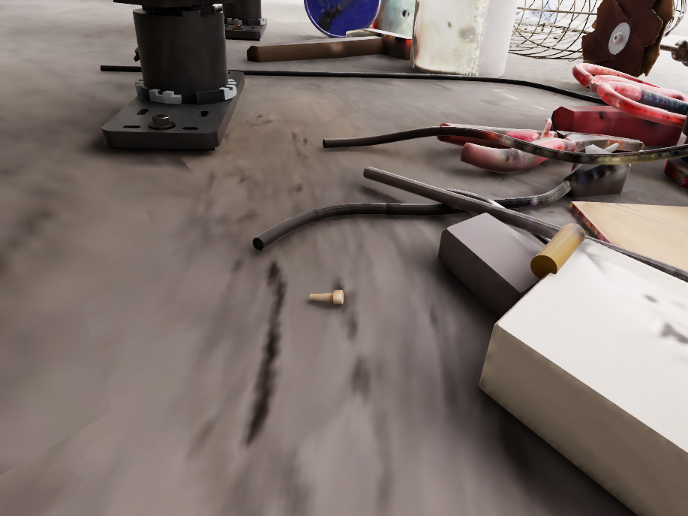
1. Compare the grey cable near (467, 201) with the black cable near (505, 140): which one is closer to the camera?
A. the black cable B. the grey cable
B. the grey cable
2. What distance separates the white rectangular block near (669, 375) from the camera?
A. 9 in B. 5 in C. 3 in
B. 5 in
3. The red handled scissors near (620, 84) to the grey cable near (467, 201), how far?
A. 12 in B. 6 in C. 17 in D. 8 in
D. 8 in
4. How far away does the hammer near (360, 37) sit from the point where this was shot?
A. 27 in B. 48 in C. 88 in
A. 27 in
5. what is distance of the red handled scissors near (620, 84) to the camera
A. 14 in B. 32 in C. 21 in D. 49 in
A. 14 in
6. Depth of point (292, 248) from the viewer?
A. 9 in B. 13 in
A. 9 in
7. Would point (308, 20) be farther from the viewpoint than point (671, 116)?
A. No B. Yes
B. Yes
8. Depth reading at point (656, 294)?
A. 10 in B. 17 in C. 6 in
C. 6 in
